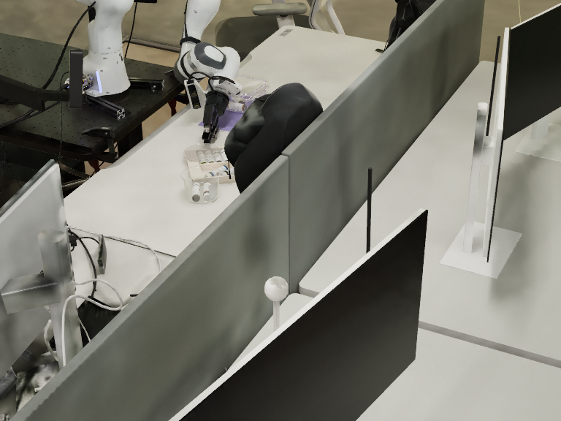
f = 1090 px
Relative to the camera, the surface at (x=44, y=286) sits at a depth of 2.31 meters.
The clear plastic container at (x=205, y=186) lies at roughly 3.16 meters from the camera.
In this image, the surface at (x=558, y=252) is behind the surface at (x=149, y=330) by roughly 0.79 meters.
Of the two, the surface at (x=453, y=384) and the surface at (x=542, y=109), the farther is the surface at (x=542, y=109).
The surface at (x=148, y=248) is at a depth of 2.99 meters.
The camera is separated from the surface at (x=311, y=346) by 1.82 meters.
